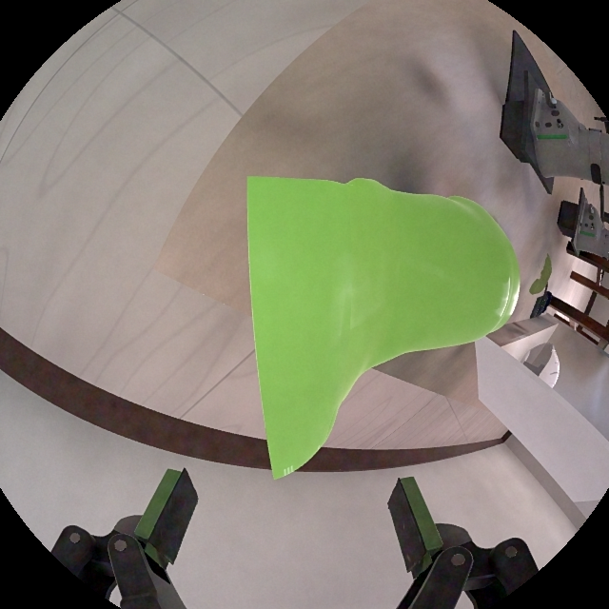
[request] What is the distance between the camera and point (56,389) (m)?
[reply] 0.262
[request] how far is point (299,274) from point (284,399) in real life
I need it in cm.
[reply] 9.9
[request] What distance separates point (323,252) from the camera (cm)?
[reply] 18.3
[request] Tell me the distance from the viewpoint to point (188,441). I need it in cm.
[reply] 39.7
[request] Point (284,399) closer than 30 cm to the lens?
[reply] Yes
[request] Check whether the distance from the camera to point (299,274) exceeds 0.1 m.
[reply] Yes
